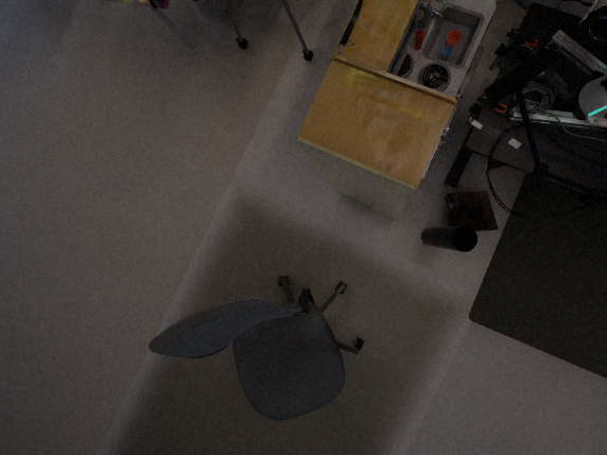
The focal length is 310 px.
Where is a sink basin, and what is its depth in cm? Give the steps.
Position in the image: (432, 50)
Edge pixels: (441, 63), (465, 8)
Span in the image = √((465 - 441)² + (63 - 8)²) = 60 px
Physical span ≈ 25.4 cm
Distance from the camera = focal length × physical span / span in the image = 310 × 25.4 / 60 = 131.2 cm
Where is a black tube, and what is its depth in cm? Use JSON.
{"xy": [445, 236], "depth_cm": 144.5}
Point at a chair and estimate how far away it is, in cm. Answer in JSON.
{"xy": [287, 337], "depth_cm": 138.1}
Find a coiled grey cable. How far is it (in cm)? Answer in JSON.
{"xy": [552, 99], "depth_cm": 108.5}
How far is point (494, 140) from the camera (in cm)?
115.1
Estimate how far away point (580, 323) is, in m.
1.708
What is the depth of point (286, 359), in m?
1.375
